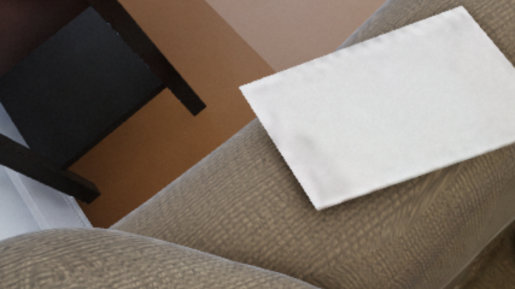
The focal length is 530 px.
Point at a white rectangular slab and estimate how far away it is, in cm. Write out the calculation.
Position in the image: (460, 111)
Edge pixels: (279, 150), (512, 66)
Span in pixels = √((512 − 279)² + (150 − 66)²) = 248 px
Real span ≈ 19.7 cm
Distance = focal length × real span / span in pixels = 530 × 19.7 / 248 = 42.1 cm
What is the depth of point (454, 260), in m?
0.525
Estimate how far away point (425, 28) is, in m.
0.444
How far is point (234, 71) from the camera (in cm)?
137.4
